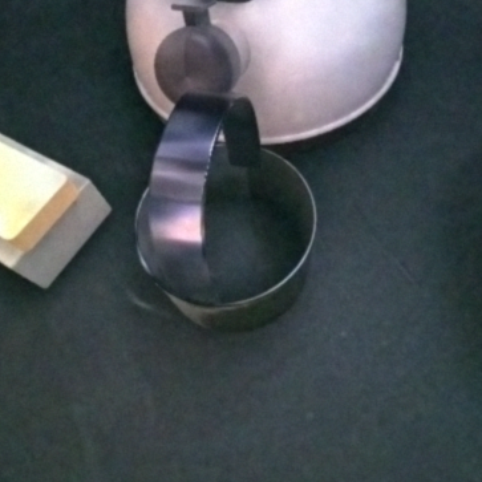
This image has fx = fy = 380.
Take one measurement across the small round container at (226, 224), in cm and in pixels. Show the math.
Real size: about 6.0 cm
Edges: (196, 322), (258, 127)
Size in the image = sqrt((258 - 196)^2 + (322 - 127)^2) = 205 px
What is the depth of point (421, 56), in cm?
18.3
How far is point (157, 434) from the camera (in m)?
0.11
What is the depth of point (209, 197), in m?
0.14
